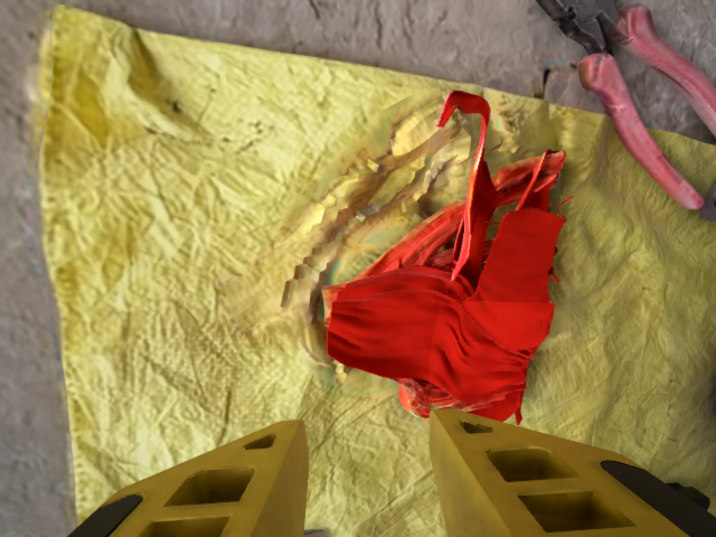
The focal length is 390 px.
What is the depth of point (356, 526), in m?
0.230
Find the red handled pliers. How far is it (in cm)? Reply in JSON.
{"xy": [691, 83], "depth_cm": 23.4}
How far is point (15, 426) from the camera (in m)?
0.184
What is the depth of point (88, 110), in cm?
15.2
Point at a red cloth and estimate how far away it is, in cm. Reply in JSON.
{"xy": [365, 314], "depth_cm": 19.1}
